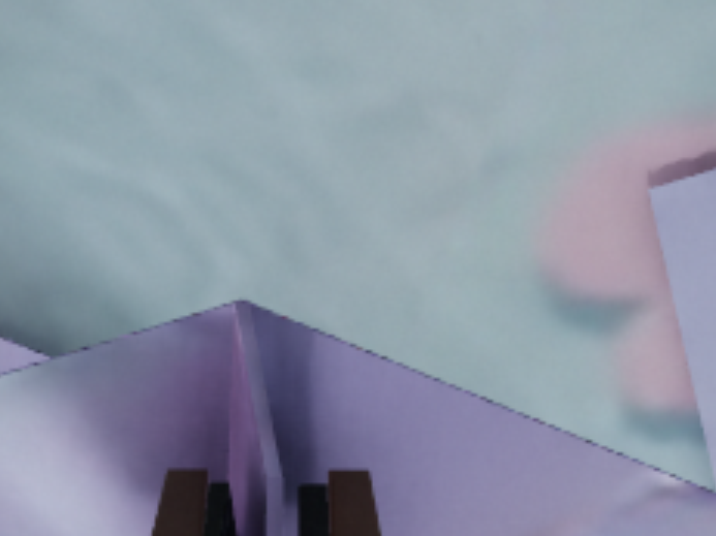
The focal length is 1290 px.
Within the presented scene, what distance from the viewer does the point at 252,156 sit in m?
0.22

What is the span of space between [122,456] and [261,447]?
0.03 meters

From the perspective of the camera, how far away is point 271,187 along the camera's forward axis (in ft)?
0.74

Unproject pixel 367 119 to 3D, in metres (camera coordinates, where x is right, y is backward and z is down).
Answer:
(0.001, -0.218, -0.024)

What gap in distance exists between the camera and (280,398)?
139 millimetres

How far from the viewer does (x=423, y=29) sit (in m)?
0.21

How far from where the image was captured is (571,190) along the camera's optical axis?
22.7cm

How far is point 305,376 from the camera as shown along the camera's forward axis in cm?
13.8

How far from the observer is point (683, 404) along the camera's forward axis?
0.26 metres

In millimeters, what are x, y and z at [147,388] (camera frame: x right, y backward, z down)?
(-23, -138, 13)

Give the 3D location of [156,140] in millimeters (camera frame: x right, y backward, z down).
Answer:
(-34, -218, -21)

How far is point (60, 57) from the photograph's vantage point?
20.9 centimetres

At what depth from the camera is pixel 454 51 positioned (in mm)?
212

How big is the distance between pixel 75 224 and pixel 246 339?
0.10m
